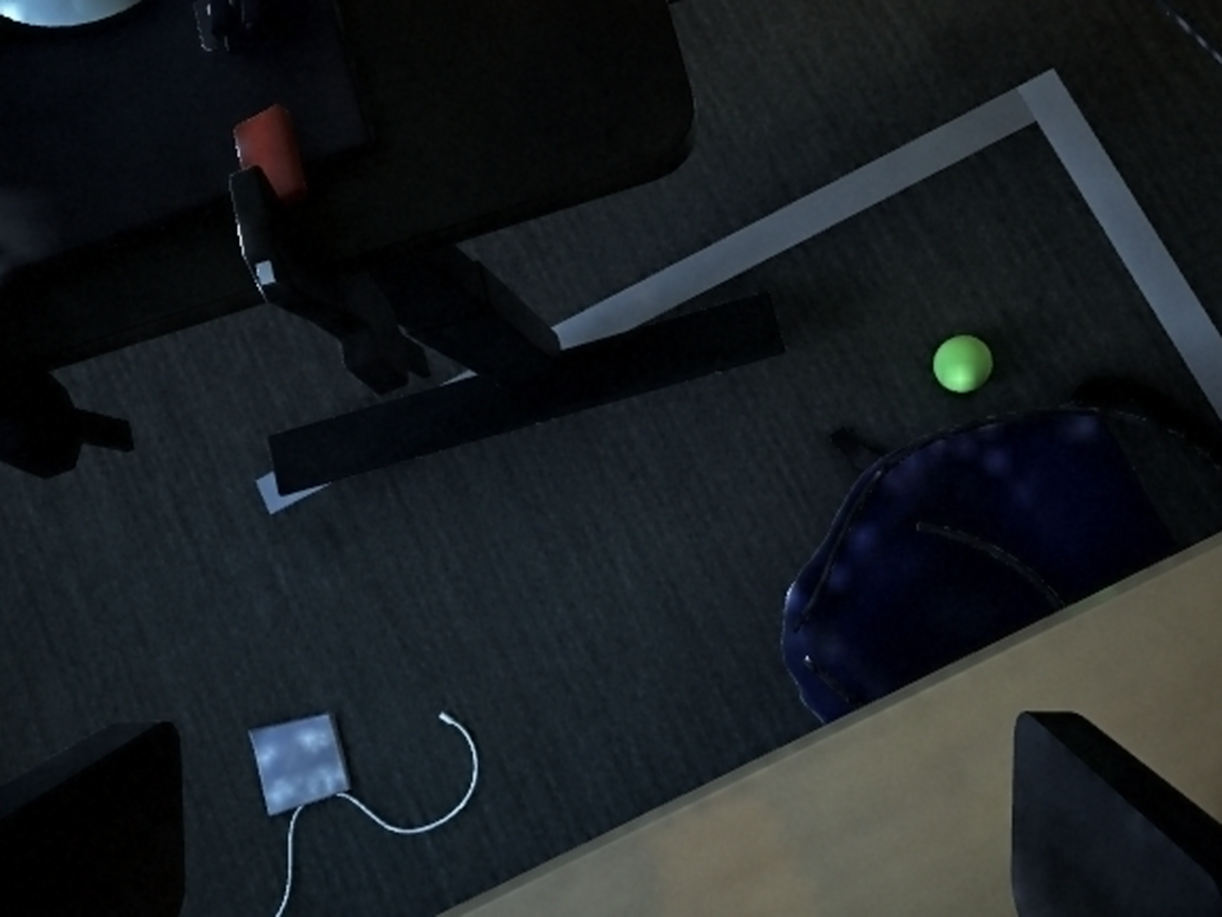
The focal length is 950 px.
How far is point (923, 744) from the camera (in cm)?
39.9
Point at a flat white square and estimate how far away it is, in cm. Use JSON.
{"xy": [295, 760], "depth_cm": 116.4}
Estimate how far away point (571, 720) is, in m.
1.138
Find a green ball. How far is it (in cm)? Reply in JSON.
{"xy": [964, 370], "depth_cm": 106.9}
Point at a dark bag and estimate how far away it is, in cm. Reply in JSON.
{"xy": [934, 531], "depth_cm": 93.5}
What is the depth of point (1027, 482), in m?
0.949
